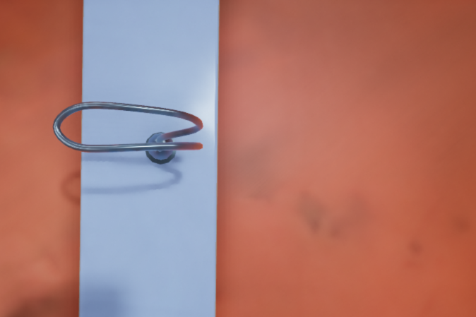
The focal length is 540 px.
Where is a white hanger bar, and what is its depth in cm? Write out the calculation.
Location: (140, 72)
Opposite edges: (80, 202), (216, 204)
Size in pixels = √((216 − 80)² + (204 − 202)²) = 136 px
True size ≈ 3.4 cm
Distance from the camera = focal length × true size / size in pixels = 540 × 3.4 / 136 = 13.5 cm
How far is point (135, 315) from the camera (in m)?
0.133
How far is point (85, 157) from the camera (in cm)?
13.2
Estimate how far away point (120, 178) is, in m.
0.132
